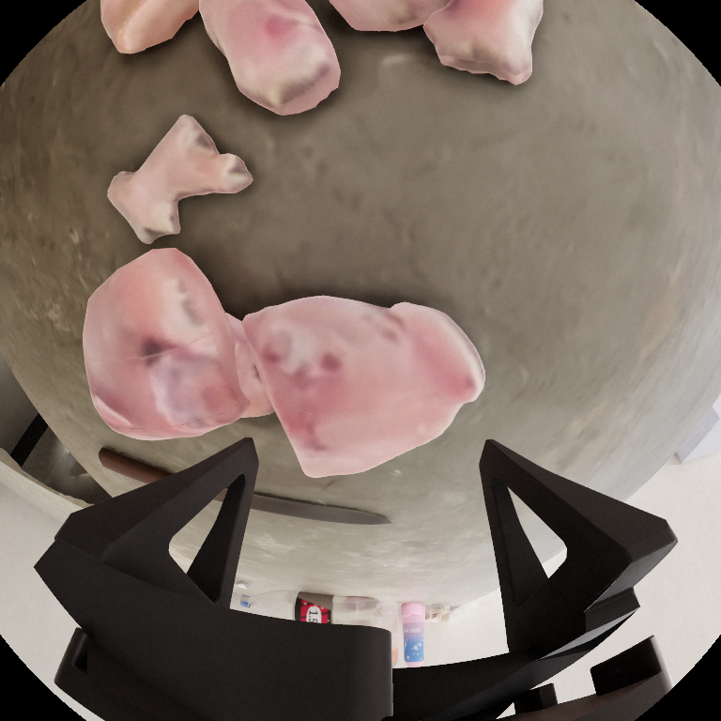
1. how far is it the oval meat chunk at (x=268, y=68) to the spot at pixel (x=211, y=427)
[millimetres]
129 millimetres
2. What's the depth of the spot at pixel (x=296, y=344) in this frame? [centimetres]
10.1 centimetres
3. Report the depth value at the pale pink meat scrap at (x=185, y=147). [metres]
0.078 metres
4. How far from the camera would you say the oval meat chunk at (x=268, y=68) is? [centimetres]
5.5 centimetres
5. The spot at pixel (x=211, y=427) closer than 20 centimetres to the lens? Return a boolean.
true
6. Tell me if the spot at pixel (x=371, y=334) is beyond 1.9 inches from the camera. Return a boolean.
true
